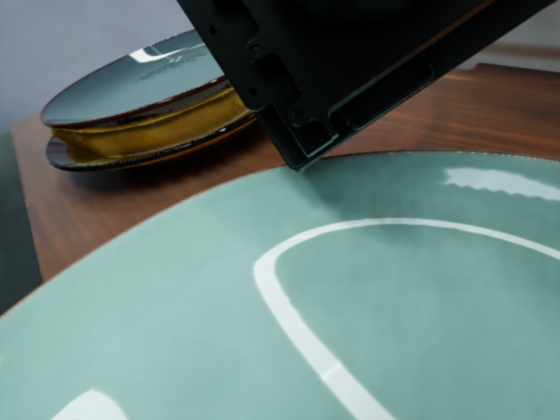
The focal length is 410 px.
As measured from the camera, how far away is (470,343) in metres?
0.09

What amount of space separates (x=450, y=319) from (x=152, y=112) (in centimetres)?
21.0

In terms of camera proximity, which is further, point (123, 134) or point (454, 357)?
point (123, 134)

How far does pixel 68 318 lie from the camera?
12.7 centimetres

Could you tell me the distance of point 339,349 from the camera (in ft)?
0.33

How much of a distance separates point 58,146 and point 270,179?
0.836 feet

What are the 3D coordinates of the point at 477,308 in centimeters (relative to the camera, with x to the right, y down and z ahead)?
(4.7, 2.3, 9.7)

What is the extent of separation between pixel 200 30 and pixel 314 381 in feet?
0.32

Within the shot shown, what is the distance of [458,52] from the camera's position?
0.12 metres

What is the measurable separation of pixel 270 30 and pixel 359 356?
84 millimetres

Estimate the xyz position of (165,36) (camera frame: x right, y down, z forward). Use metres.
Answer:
(-0.183, -0.277, 0.657)

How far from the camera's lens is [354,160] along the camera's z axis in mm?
143

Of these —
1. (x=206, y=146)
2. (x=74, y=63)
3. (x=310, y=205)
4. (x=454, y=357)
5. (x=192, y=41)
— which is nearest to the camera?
(x=454, y=357)

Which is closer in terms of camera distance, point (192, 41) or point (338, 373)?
point (338, 373)

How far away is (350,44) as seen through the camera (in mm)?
103

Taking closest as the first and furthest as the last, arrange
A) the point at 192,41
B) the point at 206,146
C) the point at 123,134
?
1. the point at 123,134
2. the point at 206,146
3. the point at 192,41

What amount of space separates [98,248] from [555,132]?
222mm

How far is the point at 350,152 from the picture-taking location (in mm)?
249

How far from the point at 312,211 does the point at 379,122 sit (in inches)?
6.04

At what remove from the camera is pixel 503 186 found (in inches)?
4.55

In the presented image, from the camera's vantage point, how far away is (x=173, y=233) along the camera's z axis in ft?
0.48

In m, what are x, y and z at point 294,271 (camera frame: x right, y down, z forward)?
(0.005, 0.019, 0.125)
